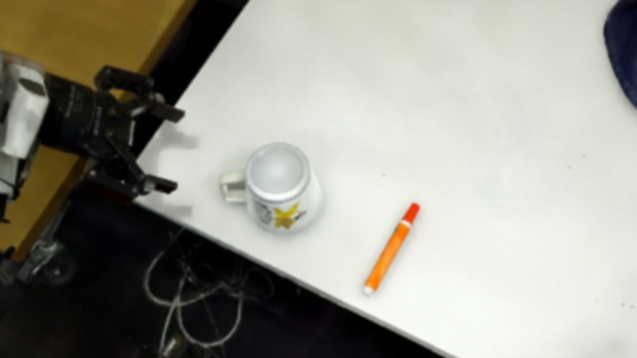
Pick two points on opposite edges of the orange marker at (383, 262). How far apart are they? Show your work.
Physical size: about 10.6 cm
Edge pixels: (365, 295), (407, 221)
Apparent size = sqrt((407 - 365)^2 + (295 - 221)^2) = 85 px
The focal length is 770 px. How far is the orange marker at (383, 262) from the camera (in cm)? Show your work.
Distance from the camera = focal length * physical size / apparent size = 770 * 10.6 / 85 = 96.0 cm
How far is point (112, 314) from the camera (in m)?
1.687
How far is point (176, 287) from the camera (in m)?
1.707
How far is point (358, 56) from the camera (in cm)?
107.8
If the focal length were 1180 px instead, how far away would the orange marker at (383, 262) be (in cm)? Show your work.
Distance from the camera = focal length * physical size / apparent size = 1180 * 10.6 / 85 = 147.2 cm
